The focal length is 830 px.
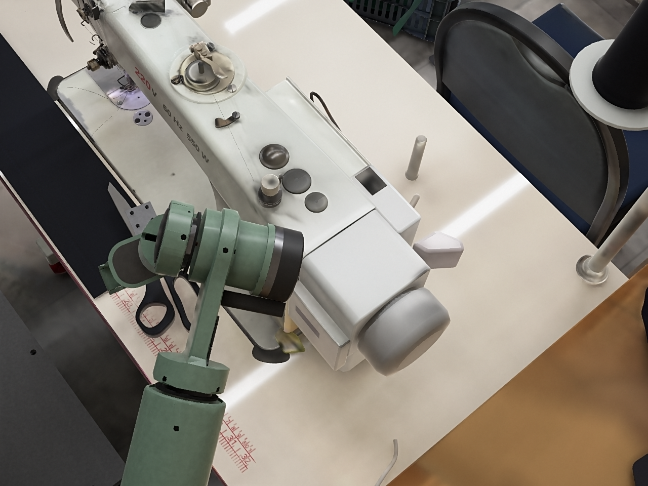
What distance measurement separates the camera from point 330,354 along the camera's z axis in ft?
2.690

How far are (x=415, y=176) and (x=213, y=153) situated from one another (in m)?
0.336

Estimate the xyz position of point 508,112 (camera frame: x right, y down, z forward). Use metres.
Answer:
(0.285, -0.202, 1.284)

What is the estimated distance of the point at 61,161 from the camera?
1.055m

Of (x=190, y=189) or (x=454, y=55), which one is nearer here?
(x=190, y=189)

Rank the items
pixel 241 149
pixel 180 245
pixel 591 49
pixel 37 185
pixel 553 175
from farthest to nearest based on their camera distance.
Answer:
pixel 553 175, pixel 37 185, pixel 241 149, pixel 591 49, pixel 180 245

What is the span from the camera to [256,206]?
804 millimetres

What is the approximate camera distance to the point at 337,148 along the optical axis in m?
0.866

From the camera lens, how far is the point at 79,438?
132.5 centimetres

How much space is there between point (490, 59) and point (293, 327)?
533mm

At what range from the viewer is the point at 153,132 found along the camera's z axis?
1.085m

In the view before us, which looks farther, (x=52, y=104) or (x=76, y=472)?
(x=76, y=472)

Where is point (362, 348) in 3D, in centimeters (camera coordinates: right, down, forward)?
(3.6, 9.8, 77.9)

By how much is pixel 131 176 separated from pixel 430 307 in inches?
18.45

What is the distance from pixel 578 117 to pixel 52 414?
92.7 centimetres

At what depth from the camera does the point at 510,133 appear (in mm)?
1329

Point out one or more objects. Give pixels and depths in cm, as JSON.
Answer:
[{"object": "black handled scissors", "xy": [152, 295], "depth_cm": 92.7}, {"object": "thread stand", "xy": [577, 77], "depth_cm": 75.0}, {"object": "grey peg", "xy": [414, 163], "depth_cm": 104.8}]

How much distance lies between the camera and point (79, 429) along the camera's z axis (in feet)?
4.370
